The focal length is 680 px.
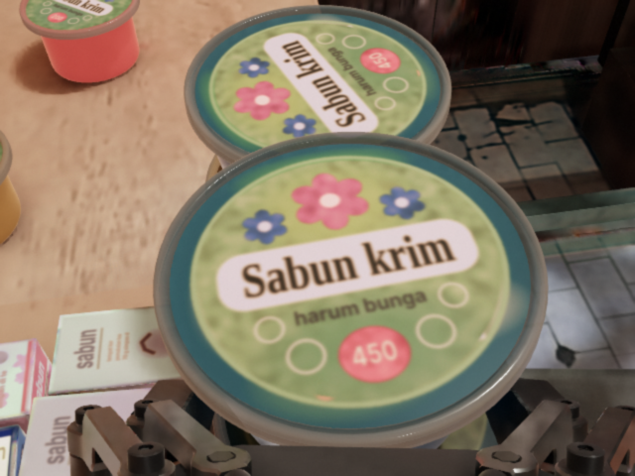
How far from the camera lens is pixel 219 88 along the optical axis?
29.0 centimetres

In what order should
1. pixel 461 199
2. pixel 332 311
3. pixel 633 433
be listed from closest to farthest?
pixel 633 433 → pixel 332 311 → pixel 461 199

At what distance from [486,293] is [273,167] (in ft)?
0.270

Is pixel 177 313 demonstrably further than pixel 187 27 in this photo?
No

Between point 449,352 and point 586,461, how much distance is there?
0.212ft

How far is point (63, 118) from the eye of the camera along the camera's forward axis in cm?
56.2

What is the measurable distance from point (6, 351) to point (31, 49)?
1.190 ft

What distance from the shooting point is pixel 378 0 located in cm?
172.9

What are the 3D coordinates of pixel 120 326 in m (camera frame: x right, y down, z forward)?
(-0.103, 0.047, 0.359)

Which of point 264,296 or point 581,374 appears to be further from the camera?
point 581,374

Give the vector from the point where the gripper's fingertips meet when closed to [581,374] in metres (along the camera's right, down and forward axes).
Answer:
(0.387, 0.159, 0.793)

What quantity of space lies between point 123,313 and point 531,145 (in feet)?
5.013

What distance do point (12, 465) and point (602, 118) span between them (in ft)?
5.273

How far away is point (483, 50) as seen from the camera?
188.7 cm

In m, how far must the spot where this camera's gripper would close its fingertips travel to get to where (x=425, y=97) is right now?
0.121

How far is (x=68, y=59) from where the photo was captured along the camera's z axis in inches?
22.53

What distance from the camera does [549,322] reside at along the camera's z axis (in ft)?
4.563

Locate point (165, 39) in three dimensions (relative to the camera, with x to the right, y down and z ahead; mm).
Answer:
(-141, -185, 635)

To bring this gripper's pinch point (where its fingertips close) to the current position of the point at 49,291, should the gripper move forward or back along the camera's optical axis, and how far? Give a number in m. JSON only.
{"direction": "forward", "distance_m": 0.212}

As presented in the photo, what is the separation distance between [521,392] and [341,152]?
0.318 ft

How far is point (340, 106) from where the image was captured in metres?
0.282

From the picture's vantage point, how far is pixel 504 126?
1.770 m

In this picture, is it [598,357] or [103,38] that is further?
[598,357]

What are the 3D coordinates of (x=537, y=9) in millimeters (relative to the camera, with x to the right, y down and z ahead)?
(582, -606, 1813)

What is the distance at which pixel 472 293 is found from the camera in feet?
0.629

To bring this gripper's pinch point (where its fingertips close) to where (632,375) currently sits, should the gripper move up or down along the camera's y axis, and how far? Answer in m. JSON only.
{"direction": "down", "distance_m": 0.160}

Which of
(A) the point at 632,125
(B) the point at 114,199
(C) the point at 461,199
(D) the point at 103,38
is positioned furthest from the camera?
(A) the point at 632,125
